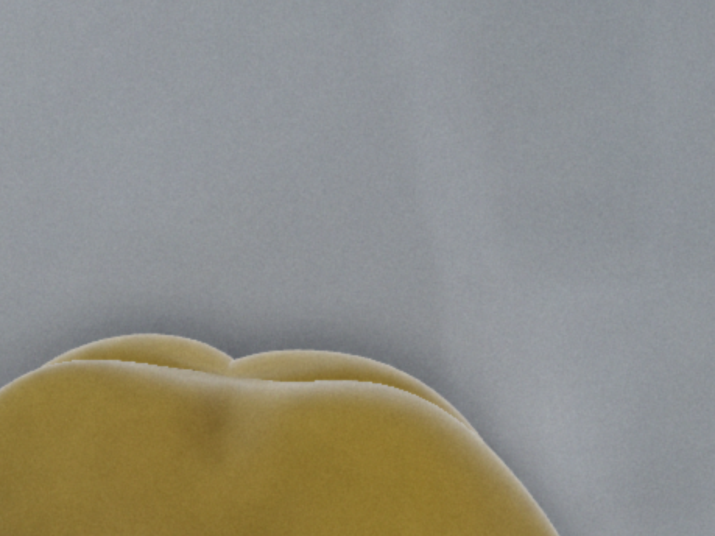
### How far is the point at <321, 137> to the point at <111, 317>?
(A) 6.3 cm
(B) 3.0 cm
B

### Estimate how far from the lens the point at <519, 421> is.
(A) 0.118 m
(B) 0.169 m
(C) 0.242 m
A

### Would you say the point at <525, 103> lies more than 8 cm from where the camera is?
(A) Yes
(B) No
A

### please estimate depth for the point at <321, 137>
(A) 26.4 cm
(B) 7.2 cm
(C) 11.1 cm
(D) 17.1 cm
C

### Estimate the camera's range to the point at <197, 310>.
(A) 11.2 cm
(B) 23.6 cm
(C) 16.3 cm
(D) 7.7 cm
A

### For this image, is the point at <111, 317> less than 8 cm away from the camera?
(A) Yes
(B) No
B

